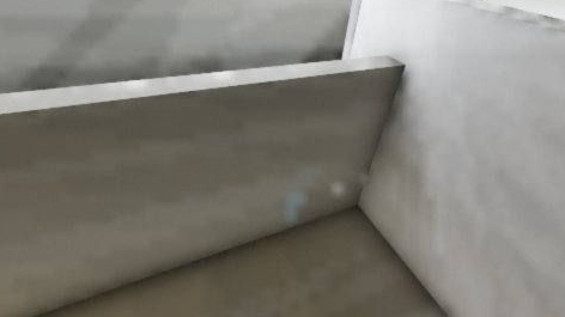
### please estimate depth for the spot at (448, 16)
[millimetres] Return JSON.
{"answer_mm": 93}

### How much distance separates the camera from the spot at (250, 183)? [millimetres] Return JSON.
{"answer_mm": 121}

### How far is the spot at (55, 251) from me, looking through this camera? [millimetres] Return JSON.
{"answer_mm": 102}

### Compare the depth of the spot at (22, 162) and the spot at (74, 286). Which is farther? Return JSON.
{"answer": "spot at (74, 286)"}

